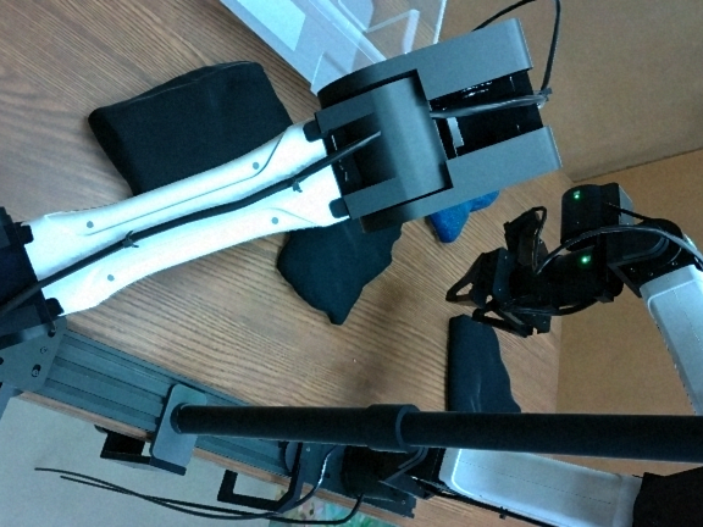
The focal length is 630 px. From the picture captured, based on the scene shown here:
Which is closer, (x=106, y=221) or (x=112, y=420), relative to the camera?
(x=106, y=221)

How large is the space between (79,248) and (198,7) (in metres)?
0.479

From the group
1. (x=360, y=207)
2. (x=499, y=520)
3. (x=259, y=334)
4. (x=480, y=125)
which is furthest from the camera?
(x=499, y=520)

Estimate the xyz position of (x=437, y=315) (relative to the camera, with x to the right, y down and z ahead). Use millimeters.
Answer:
(135, 82, 1012)

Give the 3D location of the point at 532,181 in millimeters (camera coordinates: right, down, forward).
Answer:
(371, -169, 1331)

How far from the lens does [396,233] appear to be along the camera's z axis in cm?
91.9

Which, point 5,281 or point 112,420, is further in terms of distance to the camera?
point 112,420

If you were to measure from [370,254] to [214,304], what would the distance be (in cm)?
25.5

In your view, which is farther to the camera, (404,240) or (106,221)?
(404,240)

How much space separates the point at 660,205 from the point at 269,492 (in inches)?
45.16

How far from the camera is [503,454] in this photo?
63.5 centimetres

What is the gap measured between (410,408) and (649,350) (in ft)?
2.963

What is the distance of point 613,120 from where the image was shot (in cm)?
127.3

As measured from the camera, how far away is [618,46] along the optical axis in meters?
1.107

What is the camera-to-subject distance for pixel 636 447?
1.048 ft

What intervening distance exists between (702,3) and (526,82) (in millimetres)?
801

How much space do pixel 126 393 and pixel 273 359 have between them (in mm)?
204

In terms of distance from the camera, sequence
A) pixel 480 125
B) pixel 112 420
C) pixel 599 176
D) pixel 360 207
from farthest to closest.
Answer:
1. pixel 599 176
2. pixel 112 420
3. pixel 480 125
4. pixel 360 207

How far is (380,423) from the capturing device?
0.422 metres

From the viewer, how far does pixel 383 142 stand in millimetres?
359

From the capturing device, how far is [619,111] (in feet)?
4.097

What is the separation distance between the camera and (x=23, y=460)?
3.998 feet

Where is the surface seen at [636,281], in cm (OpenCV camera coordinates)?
(26.8, 1.7, 61.9)
